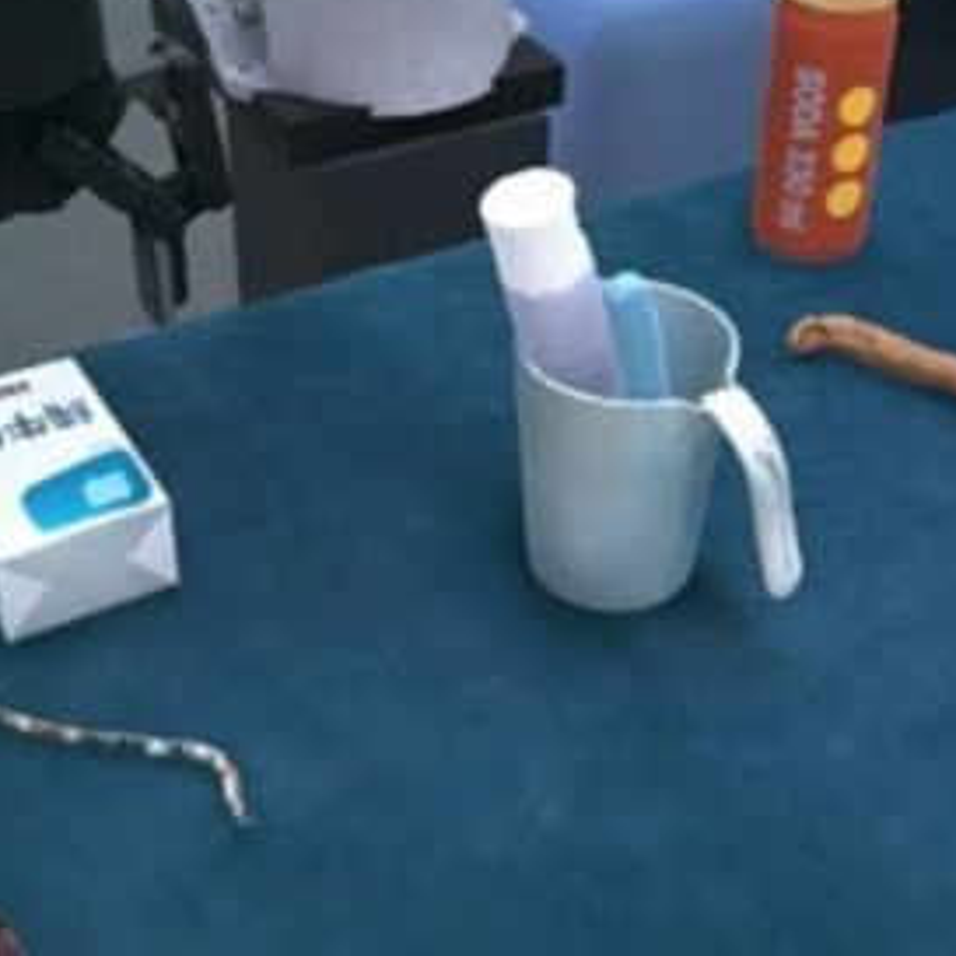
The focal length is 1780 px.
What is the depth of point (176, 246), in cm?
63.8
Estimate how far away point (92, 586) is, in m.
0.65
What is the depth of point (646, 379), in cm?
59.6
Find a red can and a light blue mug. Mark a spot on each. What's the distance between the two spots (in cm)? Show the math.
Red can: pixel (817, 208), depth ≈ 86.5 cm
Light blue mug: pixel (632, 495), depth ≈ 62.8 cm
Gap across the image ≈ 15.0 cm
Depth gap = 86.5 − 62.8 = 23.7 cm
Total distance = √(gap across the image² + depth gap²) = √(15.0² + 23.7²) = 28.0 cm
